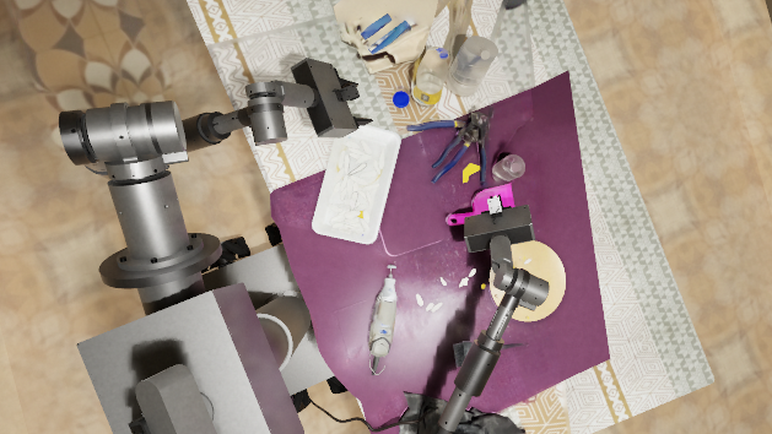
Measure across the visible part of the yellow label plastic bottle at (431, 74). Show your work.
True span: about 13.9 cm
Endpoints: (422, 104), (440, 47)
Apparent span = sqrt((440 - 422)^2 + (104 - 47)^2) = 60 px
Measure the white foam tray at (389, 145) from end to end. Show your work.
True span: about 28.7 cm
Endpoints: (342, 239), (371, 126)
Apparent span = sqrt((371 - 342)^2 + (239 - 126)^2) = 117 px
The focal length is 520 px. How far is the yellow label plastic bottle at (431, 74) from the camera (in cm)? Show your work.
Distance = focal length * true span / apparent span = 520 * 13.9 / 60 = 120.5 cm
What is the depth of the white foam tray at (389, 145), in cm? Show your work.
Distance = focal length * true span / apparent span = 520 * 28.7 / 117 = 127.6 cm
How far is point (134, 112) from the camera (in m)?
0.717
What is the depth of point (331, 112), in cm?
101.7
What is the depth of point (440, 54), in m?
1.233
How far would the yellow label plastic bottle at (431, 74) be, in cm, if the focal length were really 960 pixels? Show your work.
Distance = focal length * true span / apparent span = 960 * 13.9 / 60 = 222.4 cm
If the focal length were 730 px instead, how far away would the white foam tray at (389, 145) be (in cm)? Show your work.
Distance = focal length * true span / apparent span = 730 * 28.7 / 117 = 179.1 cm
